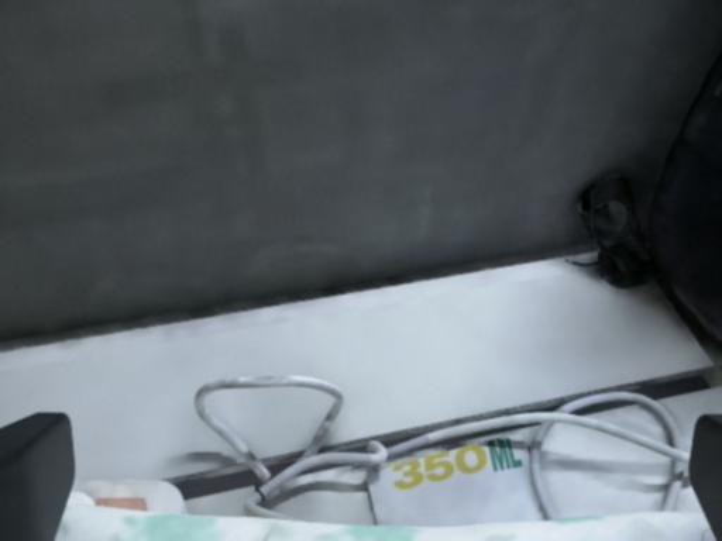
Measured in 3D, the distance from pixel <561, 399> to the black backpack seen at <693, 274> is 154 millimetres.
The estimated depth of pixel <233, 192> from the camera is 612 millimetres.
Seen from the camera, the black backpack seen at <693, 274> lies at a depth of 651 millimetres.
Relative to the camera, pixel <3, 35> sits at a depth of 478 millimetres.
